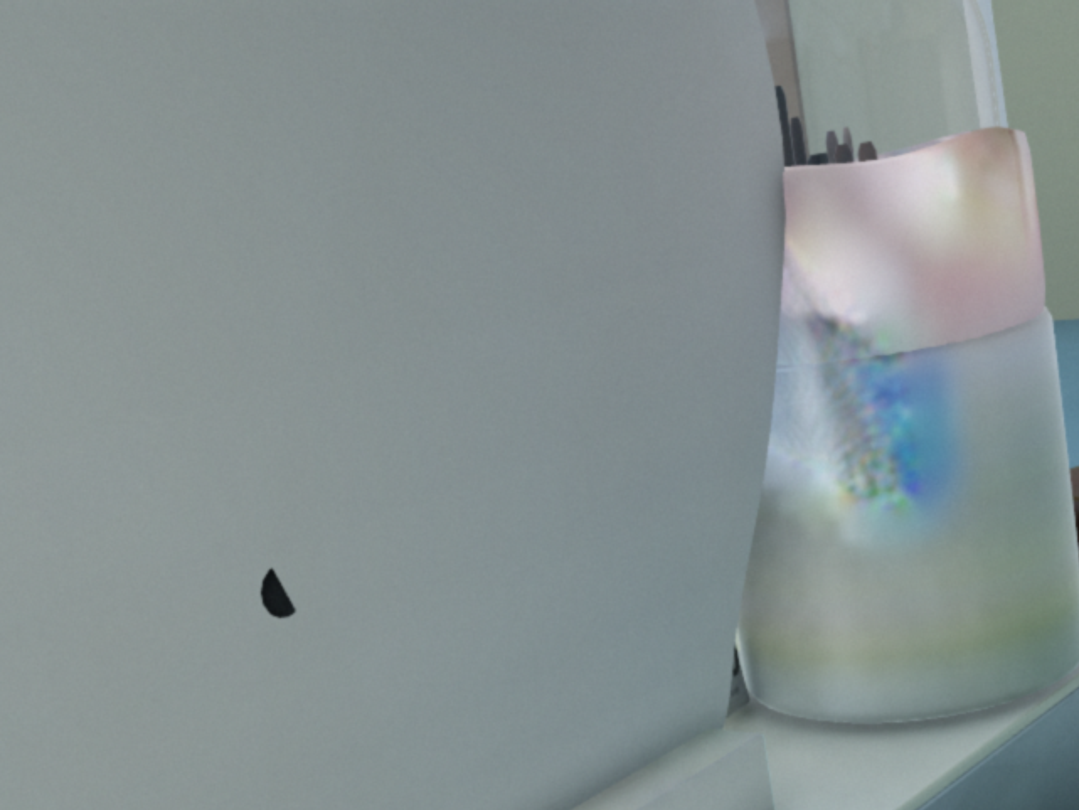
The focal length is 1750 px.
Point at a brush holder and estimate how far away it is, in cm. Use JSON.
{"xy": [935, 512], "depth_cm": 50.4}
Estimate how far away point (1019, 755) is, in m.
0.509
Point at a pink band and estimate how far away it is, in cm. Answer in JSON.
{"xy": [877, 231], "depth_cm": 48.9}
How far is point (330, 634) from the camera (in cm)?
36.4
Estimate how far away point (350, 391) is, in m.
0.368
